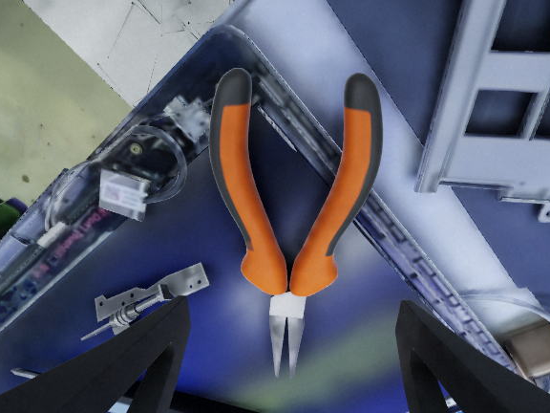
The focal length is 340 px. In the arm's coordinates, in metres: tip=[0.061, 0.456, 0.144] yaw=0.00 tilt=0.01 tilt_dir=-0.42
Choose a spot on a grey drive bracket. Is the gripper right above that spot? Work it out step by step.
Grey drive bracket: pixel (507, 162)
Going straight down, the gripper lands at: (295, 224)
Error right in the image: about 0.090 m
Error up in the image: about 0.035 m
Image right, in the arm's axes = (cos(yaw), sin(yaw)) = (cos(0.00), sin(0.00)) = (1.000, 0.000)
Image up, in the arm's axes = (-sin(yaw), cos(yaw)) = (0.000, 1.000)
Move = error right * image right + error up * image up = 0.090 * (1.000, 0.000) + 0.035 * (0.000, 1.000) = (0.090, 0.035) m
Target = tip + move = (0.061, 0.456) + (0.090, 0.035) = (0.151, 0.491) m
Distance to move = sqrt(0.090^2 + 0.035^2) = 0.097 m
Lined up (within 0.02 m)? 0.097 >= 0.02, so no
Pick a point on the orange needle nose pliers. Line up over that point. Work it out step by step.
Orange needle nose pliers: pixel (237, 171)
Going straight down, the gripper lands at: (295, 224)
Error right in the image: about -0.024 m
Error up in the image: about 0.033 m
Image right, in the arm's axes = (cos(yaw), sin(yaw)) = (cos(0.00), sin(0.00)) = (1.000, 0.000)
Image up, in the arm's axes = (-sin(yaw), cos(yaw)) = (0.000, 1.000)
Move = error right * image right + error up * image up = -0.024 * (1.000, 0.000) + 0.033 * (0.000, 1.000) = (-0.024, 0.033) m
Target = tip + move = (0.061, 0.456) + (-0.024, 0.033) = (0.037, 0.489) m
Distance to move = sqrt((-0.024)^2 + 0.033^2) = 0.041 m
Lined up before moving (within 0.02 m)? 0.041 >= 0.02, so no
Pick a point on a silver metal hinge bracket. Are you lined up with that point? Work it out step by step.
Silver metal hinge bracket: pixel (176, 285)
Going straight down, the gripper lands at: (295, 224)
Error right in the image: about -0.062 m
Error up in the image: about -0.036 m
Image right, in the arm's axes = (cos(yaw), sin(yaw)) = (cos(0.00), sin(0.00)) = (1.000, 0.000)
Image up, in the arm's axes = (-sin(yaw), cos(yaw)) = (0.000, 1.000)
Move = error right * image right + error up * image up = -0.062 * (1.000, 0.000) + (-0.036) * (0.000, 1.000) = (-0.062, -0.036) m
Target = tip + move = (0.061, 0.456) + (-0.062, -0.036) = (-0.001, 0.420) m
Distance to move = sqrt((-0.062)^2 + (-0.036)^2) = 0.072 m
Lined up (within 0.02 m)? 0.072 >= 0.02, so no
